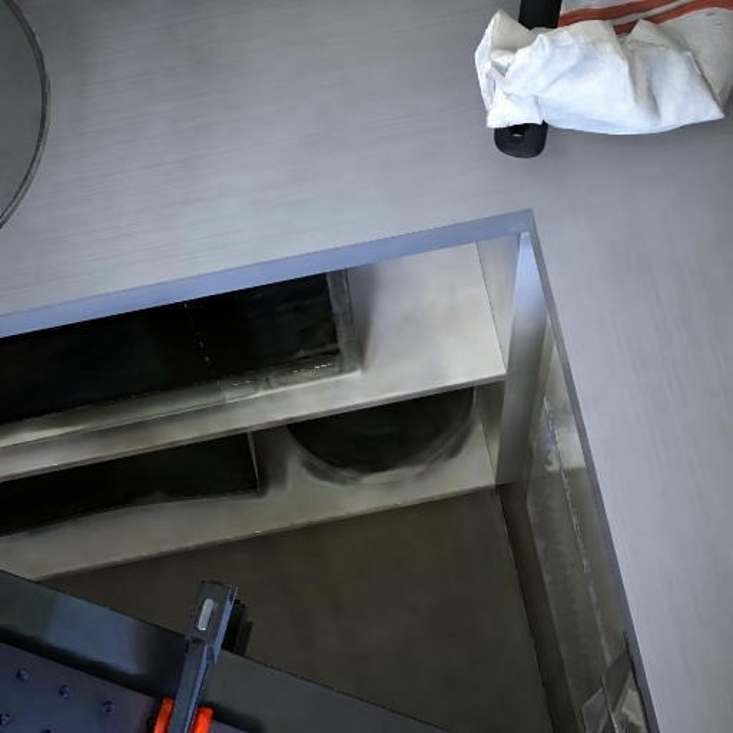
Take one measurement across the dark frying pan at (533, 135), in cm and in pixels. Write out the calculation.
Physical size ≈ 3.0 cm
Edge pixels: (495, 144), (546, 138)
Size in the image = √((546 − 495)² + (144 − 138)²) = 51 px
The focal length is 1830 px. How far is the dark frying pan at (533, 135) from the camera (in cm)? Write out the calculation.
Distance from the camera = focal length × physical size ÷ size in the image = 1830 × 3.0 ÷ 51 = 107.6 cm
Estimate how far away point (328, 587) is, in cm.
201.7
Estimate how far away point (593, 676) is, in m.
1.622
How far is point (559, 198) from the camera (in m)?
1.150
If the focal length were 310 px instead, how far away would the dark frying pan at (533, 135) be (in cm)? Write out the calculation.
Distance from the camera = focal length × physical size ÷ size in the image = 310 × 3.0 ÷ 51 = 18.2 cm
